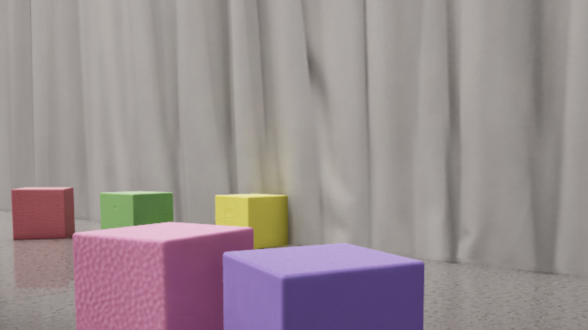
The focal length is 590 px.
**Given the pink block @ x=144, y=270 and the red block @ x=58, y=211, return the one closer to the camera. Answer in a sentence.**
The pink block is nearer the lens.

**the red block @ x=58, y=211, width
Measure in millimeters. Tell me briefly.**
Just about 66mm.

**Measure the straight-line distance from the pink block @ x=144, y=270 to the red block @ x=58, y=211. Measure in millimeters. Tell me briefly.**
About 493mm apart.

